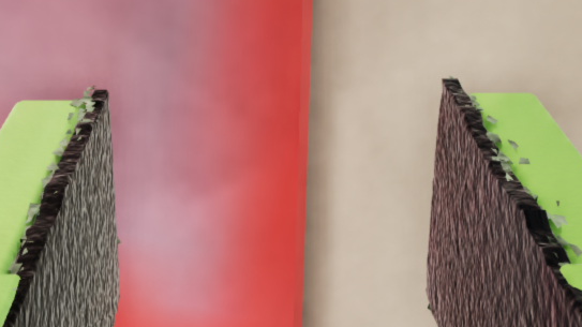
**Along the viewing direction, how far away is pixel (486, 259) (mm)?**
77 mm

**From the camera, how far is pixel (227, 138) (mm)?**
112 mm

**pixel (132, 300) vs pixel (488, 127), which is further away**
pixel (132, 300)

